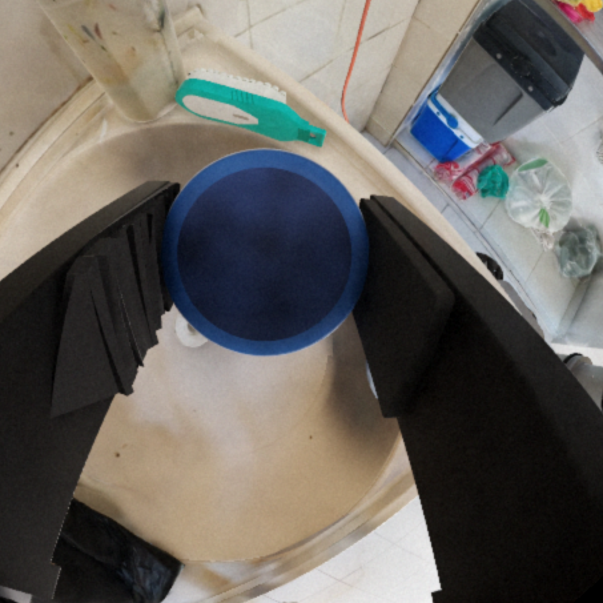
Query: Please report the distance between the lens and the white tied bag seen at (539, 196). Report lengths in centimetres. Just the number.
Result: 100.0
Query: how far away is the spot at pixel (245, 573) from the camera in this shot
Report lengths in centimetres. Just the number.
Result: 25.3
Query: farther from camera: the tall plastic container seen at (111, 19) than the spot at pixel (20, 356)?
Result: yes
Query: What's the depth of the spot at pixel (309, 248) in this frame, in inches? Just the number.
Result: 2.6
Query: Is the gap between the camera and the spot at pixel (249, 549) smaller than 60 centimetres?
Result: yes
